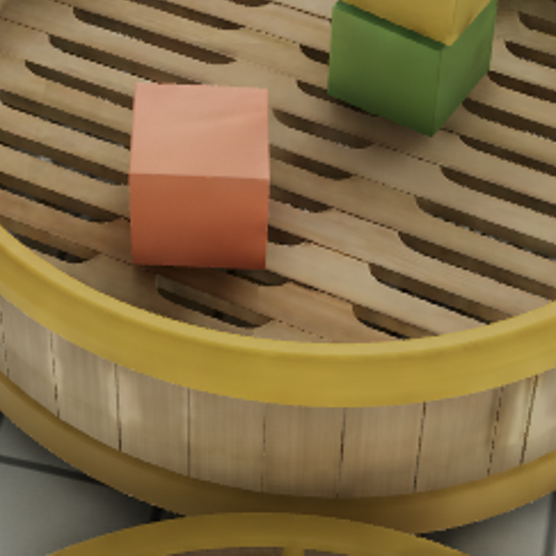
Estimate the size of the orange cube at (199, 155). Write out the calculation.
Real span: about 4.7 cm
Edges: (195, 267), (203, 85)
Span in the image = sqrt((203 - 195)^2 + (267 - 85)^2) = 182 px
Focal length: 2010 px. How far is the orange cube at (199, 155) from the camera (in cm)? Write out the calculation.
Distance = focal length * real span / span in the image = 2010 * 4.7 / 182 = 51.9 cm
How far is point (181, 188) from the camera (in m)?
0.50
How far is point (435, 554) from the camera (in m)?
0.47
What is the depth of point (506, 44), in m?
0.58
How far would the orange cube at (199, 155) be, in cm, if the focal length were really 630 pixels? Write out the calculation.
Distance = focal length * real span / span in the image = 630 * 4.7 / 182 = 16.3 cm
